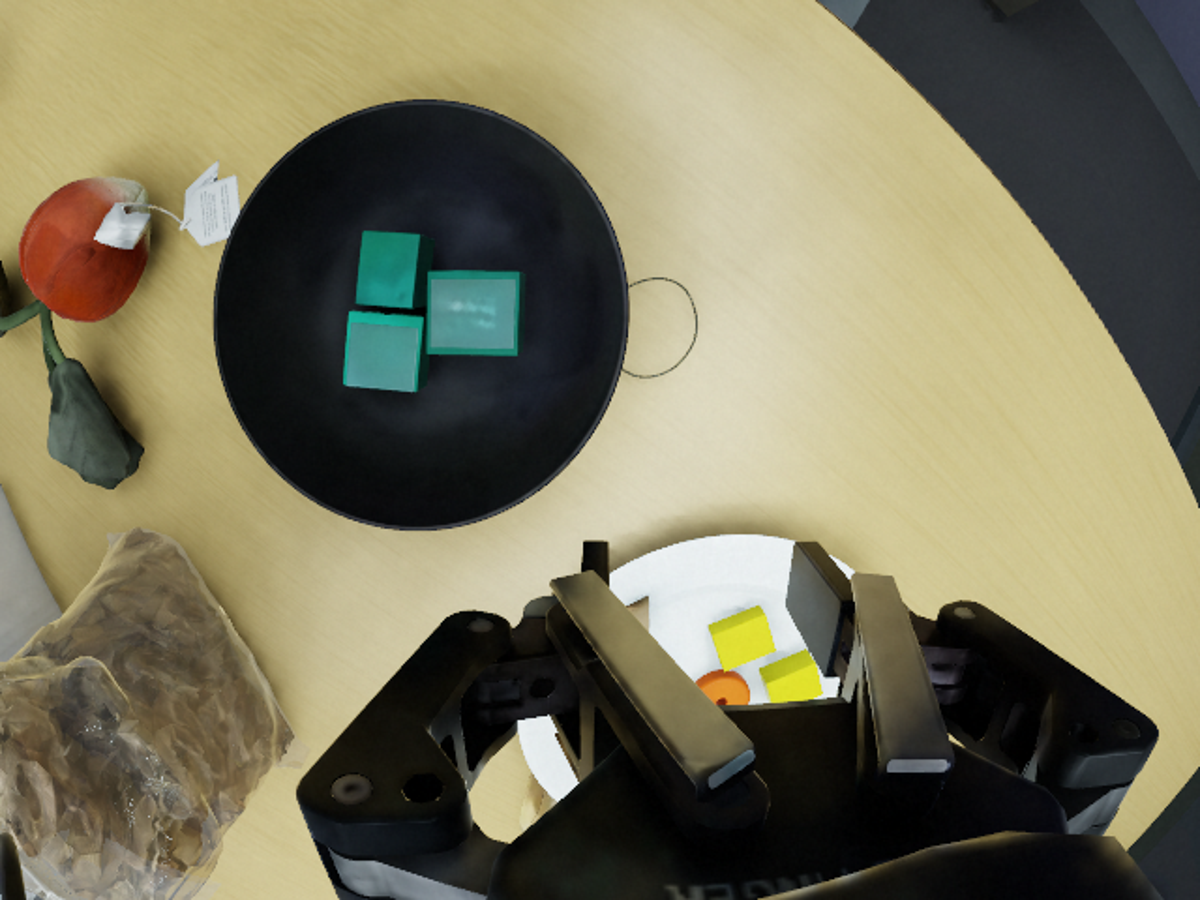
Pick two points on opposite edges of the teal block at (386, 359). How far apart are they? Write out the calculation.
Actual size ≈ 3.4 cm
Opposite edges: (384, 389), (390, 313)
Size in the image = √((390 − 384)² + (389 − 313)²) = 76 px
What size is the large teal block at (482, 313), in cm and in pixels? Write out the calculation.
Actual size ≈ 4.2 cm
Opposite edges: (427, 313), (524, 313)
Size in the image = 524 − 427 = 97 px
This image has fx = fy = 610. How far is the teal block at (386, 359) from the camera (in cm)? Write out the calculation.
Depth = focal length × actual size ÷ size in the image = 610 × 3.4 ÷ 76 = 27.3 cm
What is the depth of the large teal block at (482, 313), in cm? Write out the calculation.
Depth = focal length × actual size ÷ size in the image = 610 × 4.2 ÷ 97 = 26.4 cm
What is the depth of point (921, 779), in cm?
6.5
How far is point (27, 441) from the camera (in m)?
0.281
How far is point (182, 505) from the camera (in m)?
0.299
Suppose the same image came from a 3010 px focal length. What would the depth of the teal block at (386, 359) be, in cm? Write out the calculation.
Depth = focal length × actual size ÷ size in the image = 3010 × 3.4 ÷ 76 = 134.7 cm
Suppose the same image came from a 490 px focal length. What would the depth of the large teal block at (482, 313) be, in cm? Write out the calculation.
Depth = focal length × actual size ÷ size in the image = 490 × 4.2 ÷ 97 = 21.2 cm
